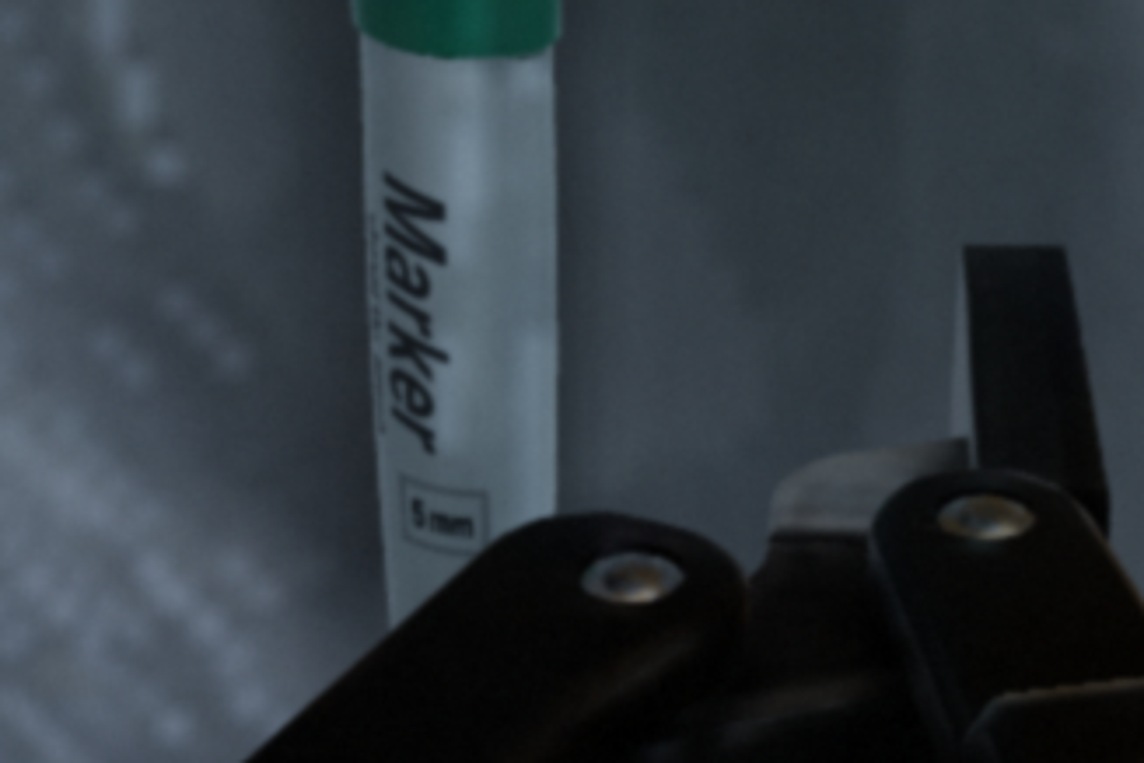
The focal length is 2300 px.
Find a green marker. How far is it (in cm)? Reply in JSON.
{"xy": [495, 369], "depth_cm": 23.4}
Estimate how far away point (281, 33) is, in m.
0.261
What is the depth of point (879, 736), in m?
0.117
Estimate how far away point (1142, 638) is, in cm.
11.0
